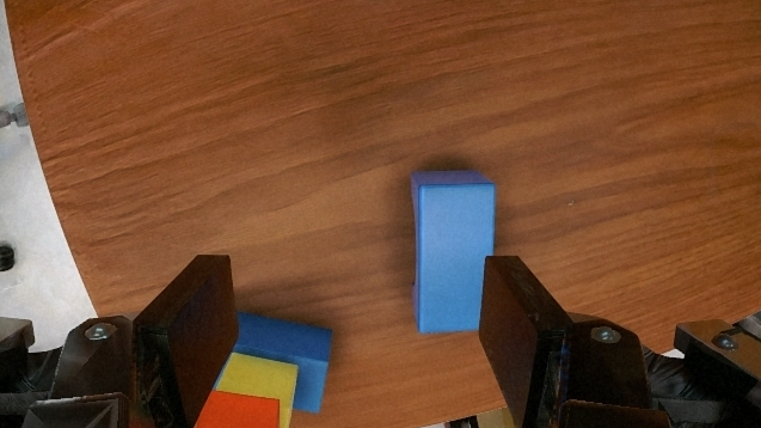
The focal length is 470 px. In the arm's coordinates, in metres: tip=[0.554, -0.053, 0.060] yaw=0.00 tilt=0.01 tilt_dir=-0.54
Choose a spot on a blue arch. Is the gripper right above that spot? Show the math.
Blue arch: pixel (458, 286)
Where the gripper would land: (361, 197)
Error right in the picture ≈ 0.037 m
Error up in the picture ≈ -0.028 m
Picture right, in the arm's axes = (cos(yaw), sin(yaw)) = (cos(0.00), sin(0.00)) = (1.000, 0.000)
Picture up, in the arm's axes = (-sin(yaw), cos(yaw)) = (0.000, 1.000)
Move = error right · picture right + error up · picture up = 0.037 · (1.000, 0.000) + (-0.028) · (0.000, 1.000) = (0.037, -0.028) m
Goal = tip + move = (0.554, -0.053) + (0.037, -0.028) = (0.591, -0.081) m
Distance to move = √(0.037² + (-0.028)²) = 0.046 m
Lined up (within 0.02 m)? 0.046 ≥ 0.02, so no
